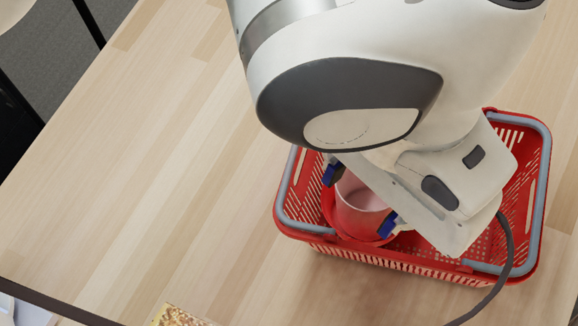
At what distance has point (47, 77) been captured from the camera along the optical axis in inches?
79.10

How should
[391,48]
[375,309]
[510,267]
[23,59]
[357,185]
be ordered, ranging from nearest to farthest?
1. [391,48]
2. [510,267]
3. [375,309]
4. [357,185]
5. [23,59]

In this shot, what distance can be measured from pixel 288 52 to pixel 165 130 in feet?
1.98

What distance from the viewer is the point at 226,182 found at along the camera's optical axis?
0.89m

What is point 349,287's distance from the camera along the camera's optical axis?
2.619 ft

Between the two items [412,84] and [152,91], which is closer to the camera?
[412,84]

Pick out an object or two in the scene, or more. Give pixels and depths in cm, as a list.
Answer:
- red basket [490, 276]: 64.8 cm

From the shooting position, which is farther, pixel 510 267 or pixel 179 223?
pixel 179 223

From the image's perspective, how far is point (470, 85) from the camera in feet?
1.28

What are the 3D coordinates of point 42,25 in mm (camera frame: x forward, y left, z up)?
(2114, 816, 455)

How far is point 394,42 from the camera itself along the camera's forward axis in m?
0.36

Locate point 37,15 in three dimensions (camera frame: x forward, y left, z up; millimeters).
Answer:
(2139, 842, 495)

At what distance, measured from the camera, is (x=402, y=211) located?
1.797ft

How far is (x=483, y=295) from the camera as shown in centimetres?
77.8

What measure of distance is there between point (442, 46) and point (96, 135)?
0.69 metres

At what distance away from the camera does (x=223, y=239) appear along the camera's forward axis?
845 mm

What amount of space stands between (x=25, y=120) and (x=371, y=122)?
1.04 metres

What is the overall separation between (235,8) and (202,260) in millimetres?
490
